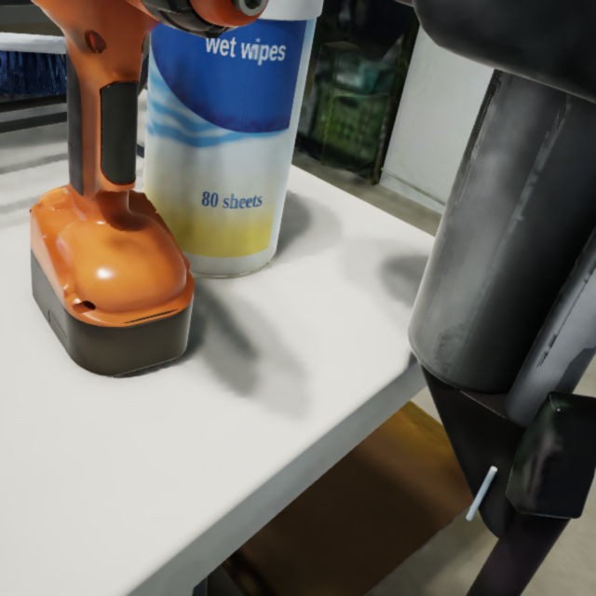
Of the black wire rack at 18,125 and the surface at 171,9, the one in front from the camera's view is the surface at 171,9.
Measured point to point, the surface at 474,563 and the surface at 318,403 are 43.8 in apart.
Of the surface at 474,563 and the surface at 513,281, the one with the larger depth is the surface at 474,563.
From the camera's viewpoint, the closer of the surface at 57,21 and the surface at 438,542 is the surface at 57,21.
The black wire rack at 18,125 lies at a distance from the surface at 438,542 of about 46.3 in.
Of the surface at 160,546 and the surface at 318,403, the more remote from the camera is the surface at 318,403.
